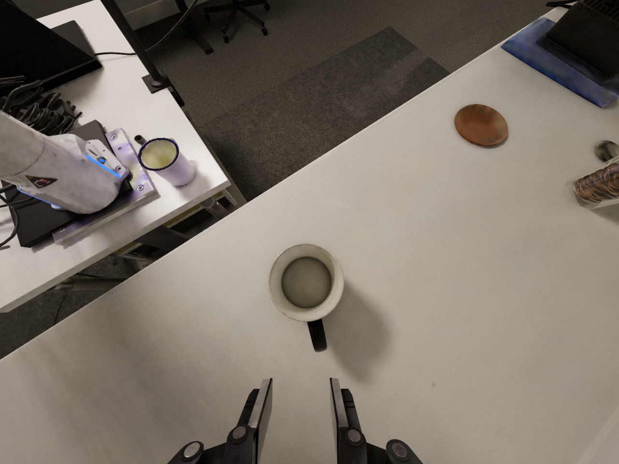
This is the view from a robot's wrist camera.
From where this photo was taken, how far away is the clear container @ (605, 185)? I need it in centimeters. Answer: 30.3 centimeters.
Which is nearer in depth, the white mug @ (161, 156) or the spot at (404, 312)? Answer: The spot at (404, 312).
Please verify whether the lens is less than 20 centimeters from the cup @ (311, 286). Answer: No.
